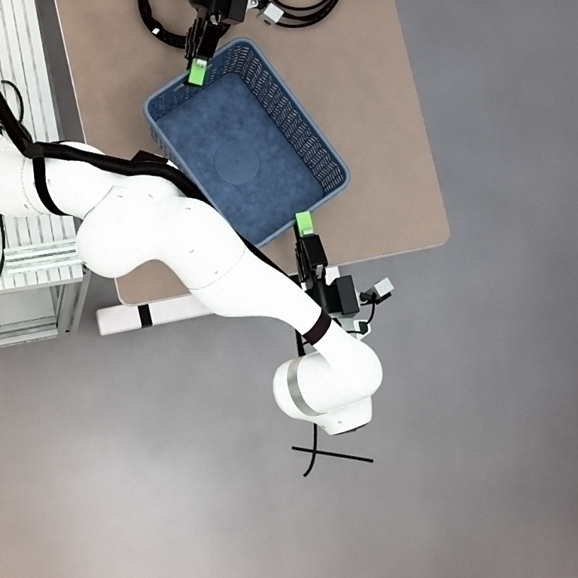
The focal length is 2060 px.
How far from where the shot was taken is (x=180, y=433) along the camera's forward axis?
4.389m

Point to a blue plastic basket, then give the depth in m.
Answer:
[257, 177], 3.486 m

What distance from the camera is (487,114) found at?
4.621m

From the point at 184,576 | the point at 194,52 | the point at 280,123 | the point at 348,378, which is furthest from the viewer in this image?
the point at 184,576

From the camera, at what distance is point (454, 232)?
14.956ft

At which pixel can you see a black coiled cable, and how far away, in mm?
[147,19], 3591 mm

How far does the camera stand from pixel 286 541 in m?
4.378

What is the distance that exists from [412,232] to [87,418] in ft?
3.498

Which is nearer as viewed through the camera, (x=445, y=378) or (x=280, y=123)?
(x=280, y=123)

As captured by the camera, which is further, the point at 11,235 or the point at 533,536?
the point at 533,536

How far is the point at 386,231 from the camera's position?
11.793 ft

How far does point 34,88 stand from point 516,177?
1335mm

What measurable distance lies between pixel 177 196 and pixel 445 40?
164.2 cm

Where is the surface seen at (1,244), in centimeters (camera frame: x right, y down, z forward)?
(-50.4, -7.7, 362.2)

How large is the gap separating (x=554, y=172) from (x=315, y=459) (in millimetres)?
848

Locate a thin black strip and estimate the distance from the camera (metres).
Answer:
(355, 457), 4.425 metres

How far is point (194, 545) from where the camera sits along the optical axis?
14.268 feet

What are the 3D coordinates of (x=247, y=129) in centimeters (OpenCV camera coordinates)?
(-7.0, -27.1, 350.0)

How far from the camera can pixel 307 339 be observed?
123.48 inches

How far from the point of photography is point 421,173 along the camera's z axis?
3623 millimetres
